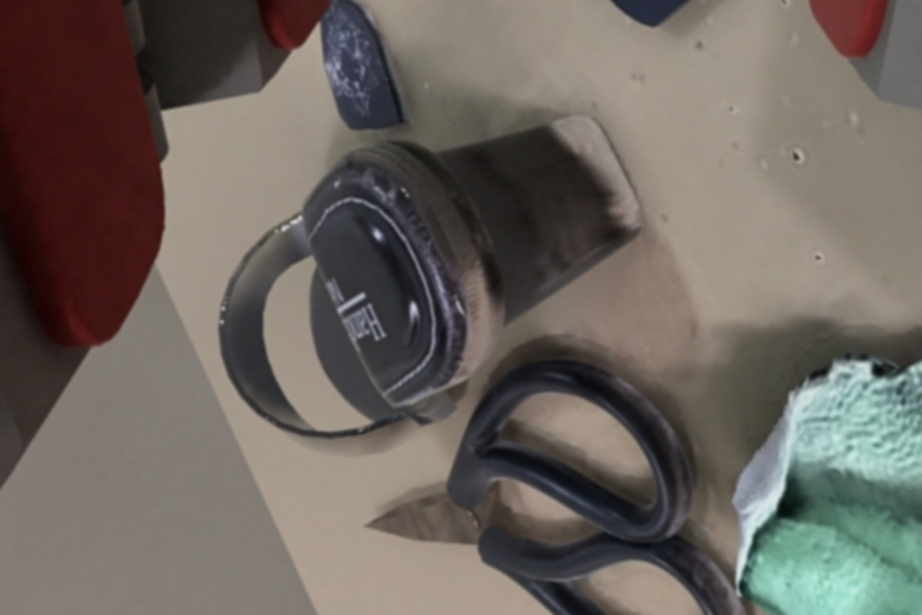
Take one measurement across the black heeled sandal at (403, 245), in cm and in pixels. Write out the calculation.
Actual size ≈ 5.4 cm
Edges: (330, 168), (496, 342)
Size in the image = √((496 - 330)² + (342 - 168)²) = 240 px
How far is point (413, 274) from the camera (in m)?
0.191
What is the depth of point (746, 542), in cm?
20.3
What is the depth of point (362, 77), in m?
0.298
